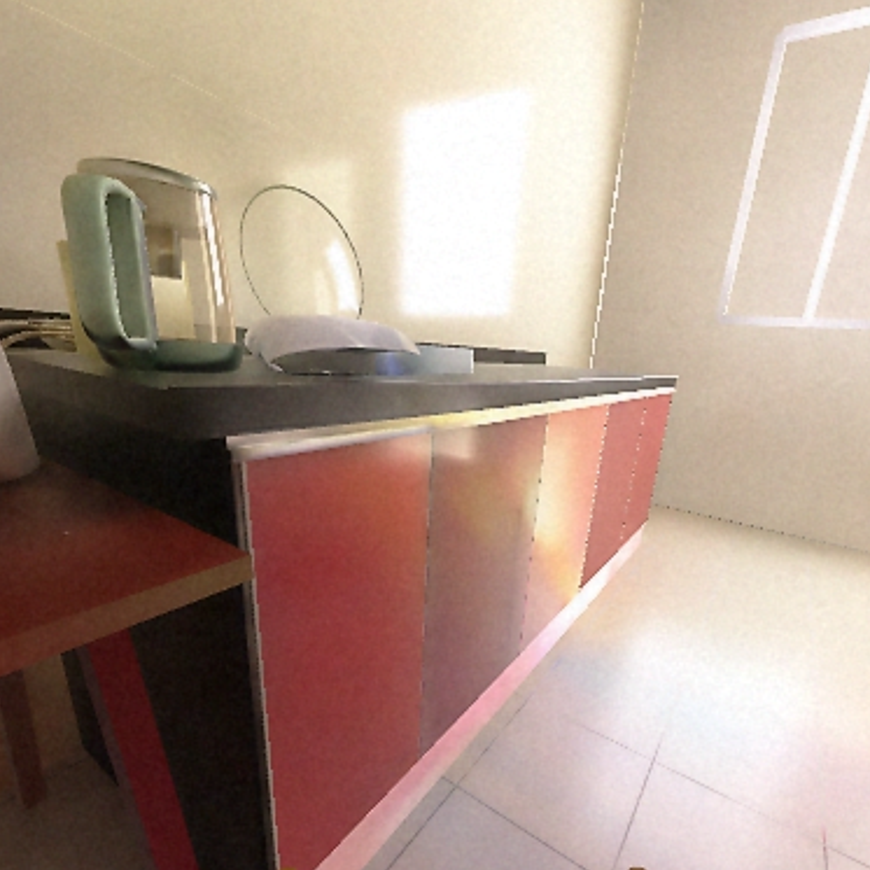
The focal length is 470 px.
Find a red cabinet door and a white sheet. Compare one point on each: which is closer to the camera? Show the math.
Red cabinet door: pixel (339, 530), depth ≈ 53.1 cm
White sheet: pixel (339, 330), depth ≈ 60.1 cm
Depths: 53.1 < 60.1
Answer: red cabinet door
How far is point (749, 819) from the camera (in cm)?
88.1
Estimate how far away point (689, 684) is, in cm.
124.0
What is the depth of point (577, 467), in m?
1.163
